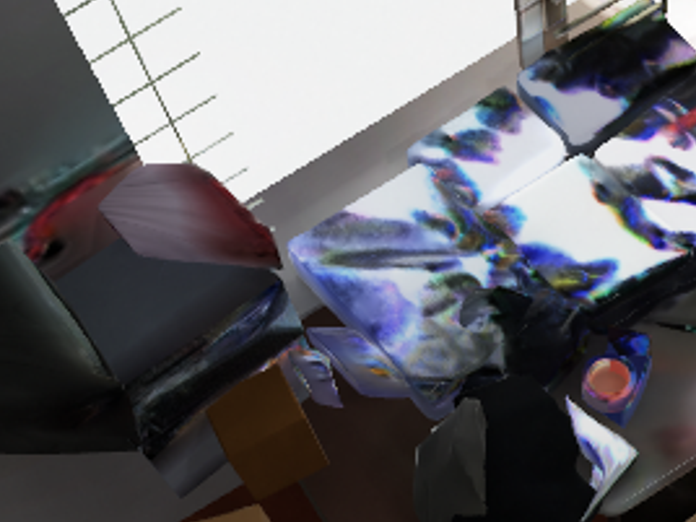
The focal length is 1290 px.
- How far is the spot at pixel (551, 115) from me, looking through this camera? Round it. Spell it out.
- Eight feet.
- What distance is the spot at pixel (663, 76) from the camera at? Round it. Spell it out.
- Eight feet.
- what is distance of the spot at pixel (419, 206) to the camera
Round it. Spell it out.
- Eight feet.
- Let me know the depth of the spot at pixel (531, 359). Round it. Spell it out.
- Seven feet.
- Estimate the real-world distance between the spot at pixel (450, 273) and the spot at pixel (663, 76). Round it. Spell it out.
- Two feet.
